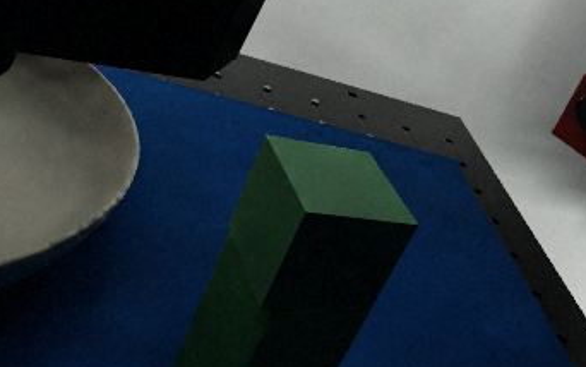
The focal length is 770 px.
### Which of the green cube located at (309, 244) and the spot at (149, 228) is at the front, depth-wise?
The green cube located at (309, 244)

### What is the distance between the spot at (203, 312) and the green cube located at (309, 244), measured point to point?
Approx. 49 mm

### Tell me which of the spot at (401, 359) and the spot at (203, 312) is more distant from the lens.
The spot at (401, 359)

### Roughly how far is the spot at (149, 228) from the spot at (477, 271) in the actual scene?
Approx. 145 mm

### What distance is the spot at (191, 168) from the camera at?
Approx. 328 mm

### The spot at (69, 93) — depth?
Approx. 317 mm

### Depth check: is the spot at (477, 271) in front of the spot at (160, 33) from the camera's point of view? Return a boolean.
False

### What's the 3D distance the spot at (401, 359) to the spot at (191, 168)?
Approx. 123 mm

